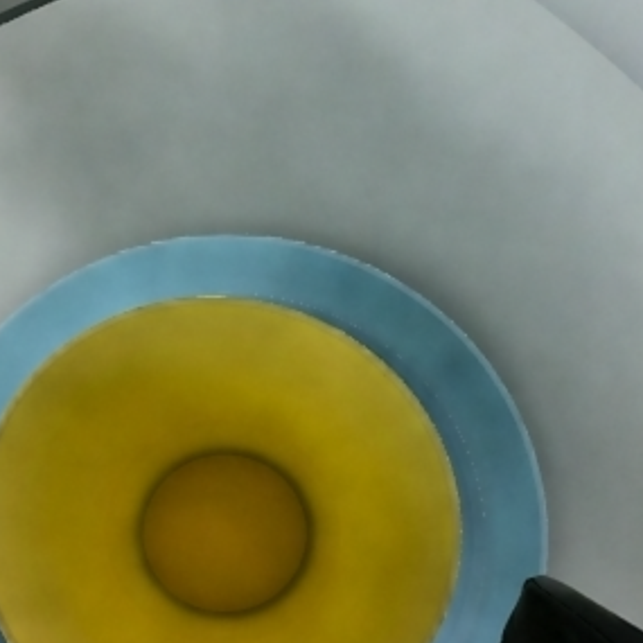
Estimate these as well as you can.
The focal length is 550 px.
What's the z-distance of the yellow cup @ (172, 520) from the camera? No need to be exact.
15 centimetres
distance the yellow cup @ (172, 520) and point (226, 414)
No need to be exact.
4 centimetres
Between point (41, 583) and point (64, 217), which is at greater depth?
point (64, 217)
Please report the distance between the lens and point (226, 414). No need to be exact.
14 centimetres
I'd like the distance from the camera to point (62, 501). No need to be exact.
10 centimetres
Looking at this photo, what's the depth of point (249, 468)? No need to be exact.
16 centimetres
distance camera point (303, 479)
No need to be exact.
15 centimetres
